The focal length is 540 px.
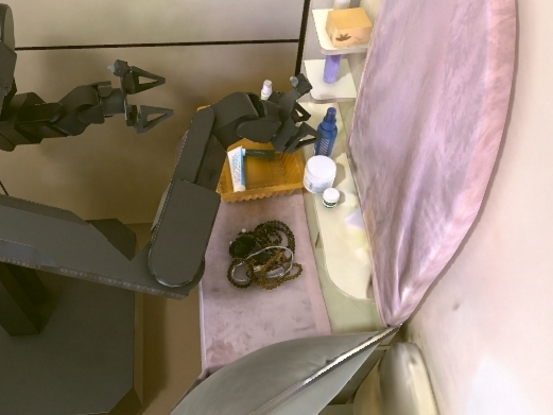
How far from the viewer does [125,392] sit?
1.432 meters

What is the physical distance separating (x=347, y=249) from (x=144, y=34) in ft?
2.396

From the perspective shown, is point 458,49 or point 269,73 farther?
point 269,73

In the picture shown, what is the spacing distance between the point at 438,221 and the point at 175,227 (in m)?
0.381

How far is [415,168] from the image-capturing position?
79.3 centimetres

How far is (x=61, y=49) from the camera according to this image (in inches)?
51.93

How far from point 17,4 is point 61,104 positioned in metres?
0.288

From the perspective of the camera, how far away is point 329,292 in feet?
3.648

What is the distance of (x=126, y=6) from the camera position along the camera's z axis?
124.3 centimetres

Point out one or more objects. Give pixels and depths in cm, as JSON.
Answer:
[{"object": "dark bead necklace", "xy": [264, 229], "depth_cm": 116.5}, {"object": "tan carton", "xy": [350, 31], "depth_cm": 97.3}]

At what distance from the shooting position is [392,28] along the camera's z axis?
2.798 feet

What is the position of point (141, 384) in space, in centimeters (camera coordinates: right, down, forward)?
(-40.7, 53.4, 162.2)

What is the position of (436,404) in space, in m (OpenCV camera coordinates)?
(0.256, 0.317, 0.899)

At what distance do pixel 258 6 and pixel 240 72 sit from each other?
0.684 ft

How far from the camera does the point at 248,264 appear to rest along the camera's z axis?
1088 millimetres

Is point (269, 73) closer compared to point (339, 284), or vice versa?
point (339, 284)

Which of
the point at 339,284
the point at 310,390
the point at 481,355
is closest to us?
the point at 481,355

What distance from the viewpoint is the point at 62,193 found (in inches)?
71.34
